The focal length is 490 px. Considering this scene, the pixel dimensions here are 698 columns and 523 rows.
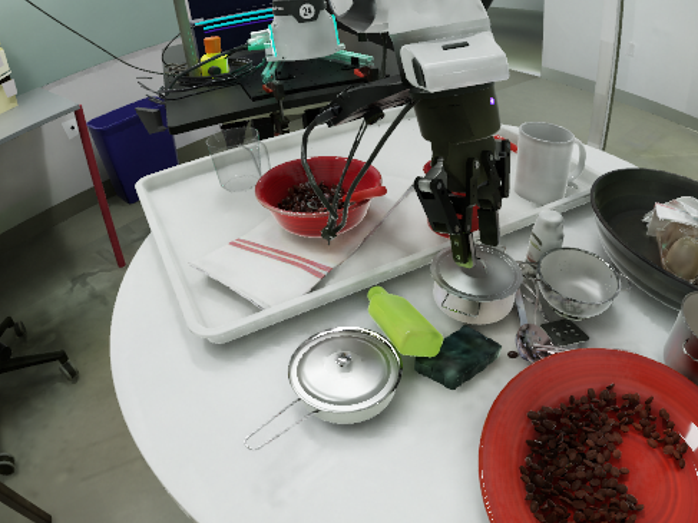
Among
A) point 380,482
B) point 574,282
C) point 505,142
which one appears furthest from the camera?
point 574,282

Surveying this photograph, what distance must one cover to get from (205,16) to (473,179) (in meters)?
1.25

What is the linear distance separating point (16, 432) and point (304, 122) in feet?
4.13

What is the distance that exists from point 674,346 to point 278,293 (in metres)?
0.41

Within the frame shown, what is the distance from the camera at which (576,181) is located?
0.73m

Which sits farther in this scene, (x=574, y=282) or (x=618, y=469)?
(x=574, y=282)

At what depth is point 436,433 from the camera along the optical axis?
1.279 ft

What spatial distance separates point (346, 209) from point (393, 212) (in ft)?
0.80

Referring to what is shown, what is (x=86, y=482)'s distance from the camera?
1.08 m

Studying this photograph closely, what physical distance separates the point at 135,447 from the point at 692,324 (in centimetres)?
129.2

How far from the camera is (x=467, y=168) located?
42.4 centimetres

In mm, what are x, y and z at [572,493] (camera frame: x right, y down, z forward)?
(182, 175, 329)

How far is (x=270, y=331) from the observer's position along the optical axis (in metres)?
0.50

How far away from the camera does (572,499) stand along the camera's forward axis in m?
0.32

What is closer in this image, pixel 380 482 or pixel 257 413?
pixel 380 482

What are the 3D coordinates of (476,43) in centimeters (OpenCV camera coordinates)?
(9.9, -16.7, 34.4)

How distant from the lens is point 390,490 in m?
0.35

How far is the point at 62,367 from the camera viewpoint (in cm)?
135.5

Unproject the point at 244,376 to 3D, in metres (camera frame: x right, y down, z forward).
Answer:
(-0.099, 0.109, 0.451)

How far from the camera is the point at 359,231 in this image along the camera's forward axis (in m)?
0.63

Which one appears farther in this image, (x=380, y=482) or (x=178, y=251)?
(x=178, y=251)

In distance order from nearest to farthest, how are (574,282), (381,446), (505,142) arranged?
(381,446), (505,142), (574,282)

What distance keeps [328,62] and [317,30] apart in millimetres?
146
